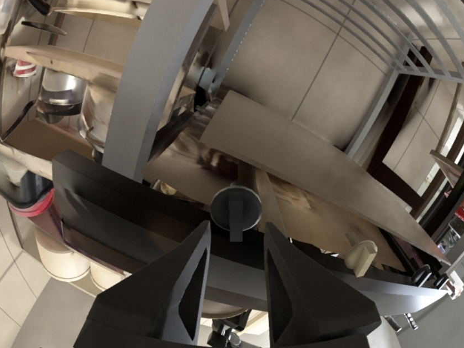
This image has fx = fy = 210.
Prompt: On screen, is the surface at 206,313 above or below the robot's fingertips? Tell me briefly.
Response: In the 2D image, the surface at 206,313 is below the robot's fingertips.

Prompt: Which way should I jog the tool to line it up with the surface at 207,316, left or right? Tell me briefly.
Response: The surface at 207,316 is positioned to the gripper's left.

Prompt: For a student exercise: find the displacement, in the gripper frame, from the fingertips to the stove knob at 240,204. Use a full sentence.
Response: In the end effector's own frame, reaching the stove knob at 240,204 takes a move of 0.1 cm to the right, 1.1 cm up and 0.9 cm forward.

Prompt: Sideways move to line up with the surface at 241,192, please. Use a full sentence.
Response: The left/right gap between the gripper fingers and the surface at 241,192 measures 0.2 cm to the right.

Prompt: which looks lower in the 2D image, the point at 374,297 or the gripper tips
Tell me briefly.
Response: The point at 374,297 is lower in the 2D image.

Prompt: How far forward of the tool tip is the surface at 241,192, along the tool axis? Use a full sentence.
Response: Only counting the approach direction, the surface at 241,192 is forward of the fingertip plane by 1.8 cm.

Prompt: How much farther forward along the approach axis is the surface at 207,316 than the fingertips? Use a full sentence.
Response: The forward distance from the fingertips along the approach axis to the surface at 207,316 is 6.2 cm.

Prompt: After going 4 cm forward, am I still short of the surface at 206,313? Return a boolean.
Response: true

